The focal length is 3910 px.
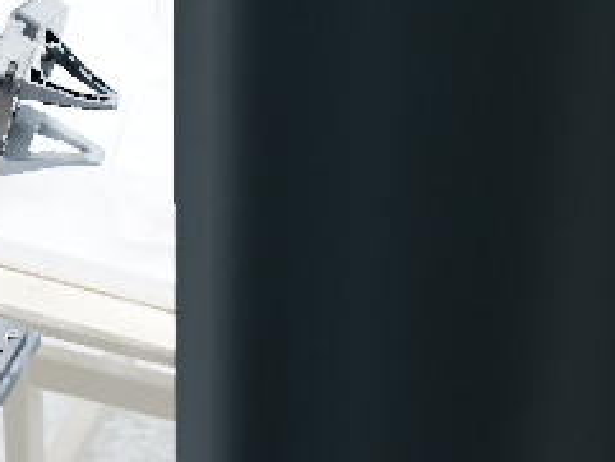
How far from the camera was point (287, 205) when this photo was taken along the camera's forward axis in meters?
1.447

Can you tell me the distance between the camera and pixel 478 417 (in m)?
1.548

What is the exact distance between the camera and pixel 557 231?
146.3 centimetres

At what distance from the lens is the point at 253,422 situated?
1.522 meters

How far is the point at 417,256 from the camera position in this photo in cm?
148.9

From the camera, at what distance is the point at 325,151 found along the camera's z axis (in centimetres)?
143.2

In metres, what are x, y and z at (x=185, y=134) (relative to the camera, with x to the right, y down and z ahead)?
(-0.046, -0.037, 1.479)

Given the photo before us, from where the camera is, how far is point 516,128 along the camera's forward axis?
144.9 cm

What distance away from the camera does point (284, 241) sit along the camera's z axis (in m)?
1.458

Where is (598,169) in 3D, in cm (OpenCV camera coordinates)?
(10.6, -2.2, 142.5)

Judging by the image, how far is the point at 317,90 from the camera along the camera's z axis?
1.412 m
